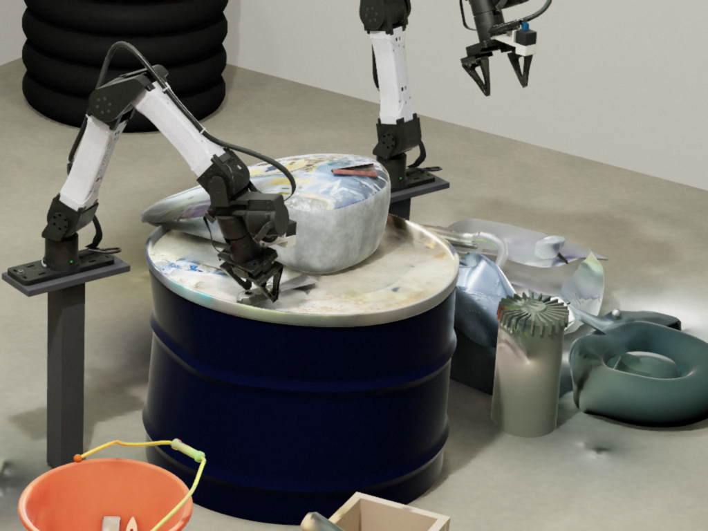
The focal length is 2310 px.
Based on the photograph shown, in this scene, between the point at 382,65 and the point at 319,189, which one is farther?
the point at 382,65

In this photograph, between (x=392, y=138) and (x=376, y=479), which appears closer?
(x=376, y=479)

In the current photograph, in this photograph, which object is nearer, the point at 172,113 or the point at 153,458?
the point at 172,113

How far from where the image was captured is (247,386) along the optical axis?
4.256 m

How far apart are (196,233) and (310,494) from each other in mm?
564

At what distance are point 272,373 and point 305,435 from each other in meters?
0.137

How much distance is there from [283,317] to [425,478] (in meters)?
0.515

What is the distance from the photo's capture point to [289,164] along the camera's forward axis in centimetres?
452.9

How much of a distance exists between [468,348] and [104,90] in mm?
1177

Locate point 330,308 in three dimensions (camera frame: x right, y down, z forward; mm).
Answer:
(-43, 78, 4252)

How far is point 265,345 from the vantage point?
4214 mm

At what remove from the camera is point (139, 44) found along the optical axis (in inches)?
238.76

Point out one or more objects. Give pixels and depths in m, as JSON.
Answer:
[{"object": "orange bucket", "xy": [100, 480], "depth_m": 4.127}, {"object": "curved metal tube", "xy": [504, 247], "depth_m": 5.116}]

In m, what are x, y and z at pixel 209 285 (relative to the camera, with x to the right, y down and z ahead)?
(-0.268, 0.038, 4.309)

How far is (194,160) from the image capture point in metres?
4.090

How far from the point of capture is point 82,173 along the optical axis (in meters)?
4.208

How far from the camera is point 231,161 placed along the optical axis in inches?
161.54

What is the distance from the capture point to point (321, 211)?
14.181 feet
